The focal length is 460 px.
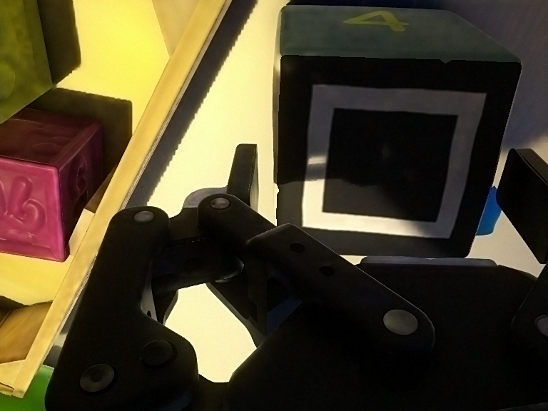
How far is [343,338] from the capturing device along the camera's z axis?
0.083 m

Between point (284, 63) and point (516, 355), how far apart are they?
0.340 feet

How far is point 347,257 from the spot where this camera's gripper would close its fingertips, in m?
0.123

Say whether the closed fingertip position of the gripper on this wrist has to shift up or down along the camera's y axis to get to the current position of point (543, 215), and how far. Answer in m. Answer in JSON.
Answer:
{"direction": "down", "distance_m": 0.022}

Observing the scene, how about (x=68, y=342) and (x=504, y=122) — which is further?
(x=504, y=122)

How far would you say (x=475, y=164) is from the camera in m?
0.157

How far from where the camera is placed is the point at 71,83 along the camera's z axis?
0.229m

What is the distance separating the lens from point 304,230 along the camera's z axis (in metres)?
0.175

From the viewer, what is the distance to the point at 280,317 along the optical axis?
10.8cm

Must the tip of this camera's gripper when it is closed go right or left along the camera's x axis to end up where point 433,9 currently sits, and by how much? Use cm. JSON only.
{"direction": "right", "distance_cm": 3.3}

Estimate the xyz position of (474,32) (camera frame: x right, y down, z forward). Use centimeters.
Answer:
(7.2, -6.2, 16.5)

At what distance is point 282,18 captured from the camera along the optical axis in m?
0.185

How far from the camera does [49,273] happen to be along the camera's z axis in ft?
0.973

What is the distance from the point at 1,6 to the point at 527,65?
23.4cm

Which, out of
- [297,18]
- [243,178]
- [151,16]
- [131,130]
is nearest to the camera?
[243,178]

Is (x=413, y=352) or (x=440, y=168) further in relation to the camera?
(x=440, y=168)

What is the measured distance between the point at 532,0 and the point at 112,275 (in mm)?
212

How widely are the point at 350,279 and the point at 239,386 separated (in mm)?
28

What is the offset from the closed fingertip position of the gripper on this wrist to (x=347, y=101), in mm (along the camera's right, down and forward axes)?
(-13, -14, -24)

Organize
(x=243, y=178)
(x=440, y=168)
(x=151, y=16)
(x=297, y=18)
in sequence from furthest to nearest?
(x=151, y=16) → (x=297, y=18) → (x=440, y=168) → (x=243, y=178)

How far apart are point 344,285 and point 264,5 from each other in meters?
0.164

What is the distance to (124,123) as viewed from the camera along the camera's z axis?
0.786 feet

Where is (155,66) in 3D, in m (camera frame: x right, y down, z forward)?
(-0.058, -0.067, 0.223)

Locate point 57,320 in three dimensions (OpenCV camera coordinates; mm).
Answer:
(-117, 62, 248)

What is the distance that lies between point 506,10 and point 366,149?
11.2cm

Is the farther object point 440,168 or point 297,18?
point 297,18

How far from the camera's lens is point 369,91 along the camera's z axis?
14.6 cm
